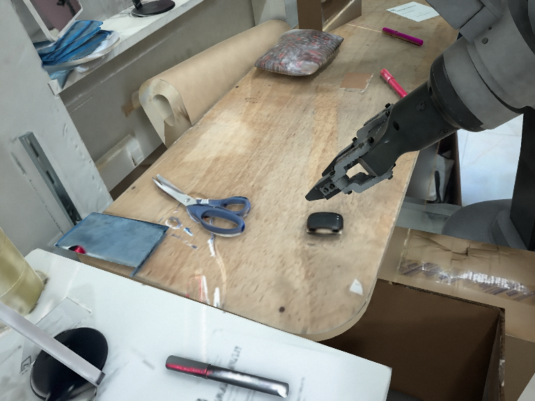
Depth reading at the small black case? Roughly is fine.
I'd say 55 centimetres.
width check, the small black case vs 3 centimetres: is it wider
yes
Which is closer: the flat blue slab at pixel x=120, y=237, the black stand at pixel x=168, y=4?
The flat blue slab sits closer.
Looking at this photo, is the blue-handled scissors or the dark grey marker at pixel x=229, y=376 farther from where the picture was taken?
The blue-handled scissors is further.
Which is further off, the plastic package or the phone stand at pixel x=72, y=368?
The plastic package, by depth.
